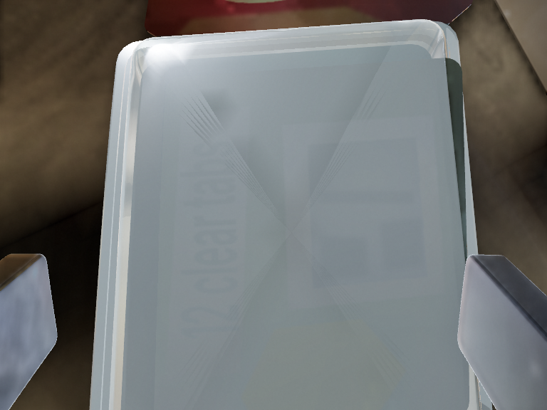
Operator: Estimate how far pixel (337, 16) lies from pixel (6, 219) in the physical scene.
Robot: 0.116 m
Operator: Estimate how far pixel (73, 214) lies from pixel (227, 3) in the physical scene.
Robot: 0.079 m
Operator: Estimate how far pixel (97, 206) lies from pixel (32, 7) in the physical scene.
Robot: 0.077 m
